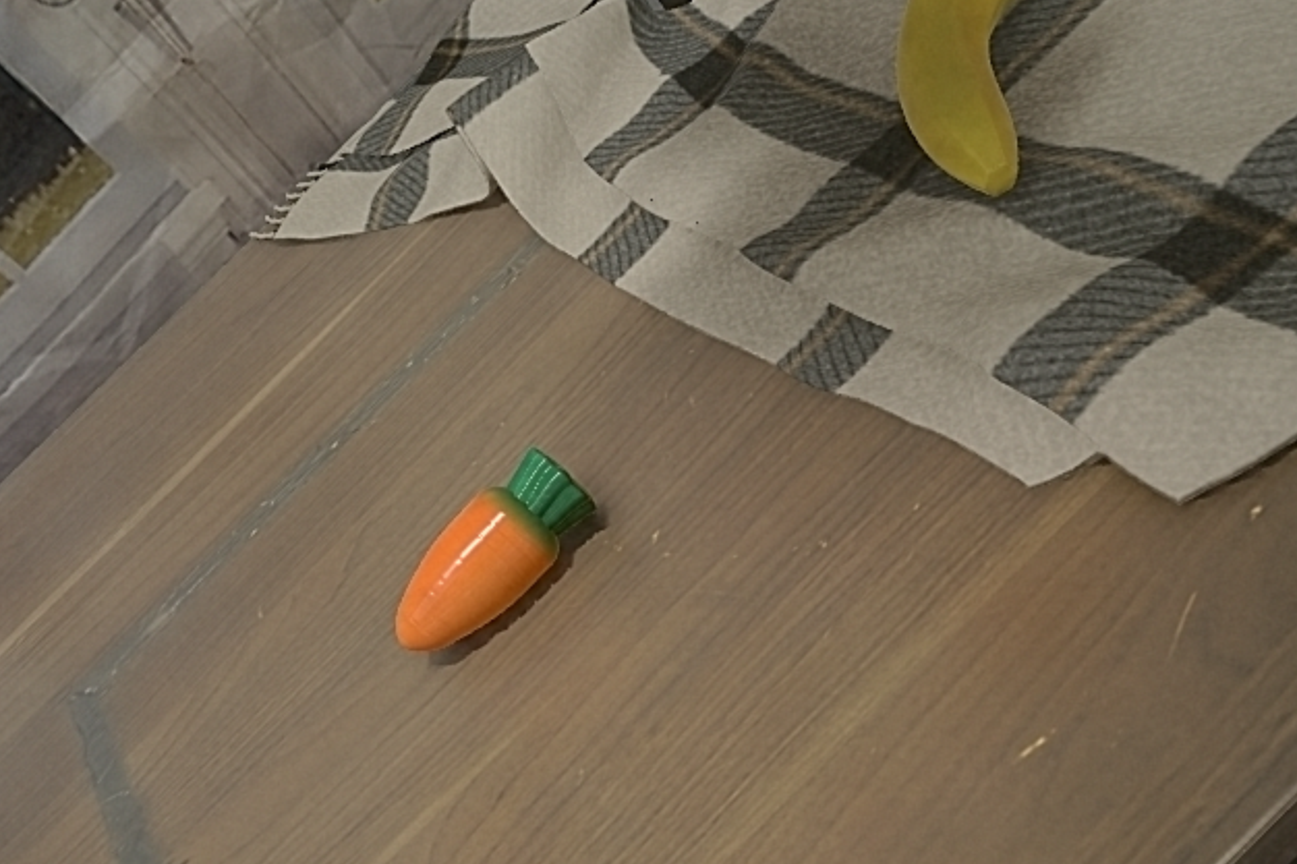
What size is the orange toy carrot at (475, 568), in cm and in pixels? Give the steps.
Actual size ~ 9.1 cm
Edge pixels: (400, 644), (569, 474)
Apparent size = sqrt((569 - 400)**2 + (644 - 474)**2) = 240 px
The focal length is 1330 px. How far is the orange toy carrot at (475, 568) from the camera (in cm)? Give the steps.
Depth = focal length * actual size / apparent size = 1330 * 9.1 / 240 = 50.4 cm
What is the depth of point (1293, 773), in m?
0.33
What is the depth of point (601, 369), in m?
0.58
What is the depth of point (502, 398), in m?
0.61
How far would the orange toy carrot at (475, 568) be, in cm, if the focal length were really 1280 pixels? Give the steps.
Depth = focal length * actual size / apparent size = 1280 * 9.1 / 240 = 48.5 cm
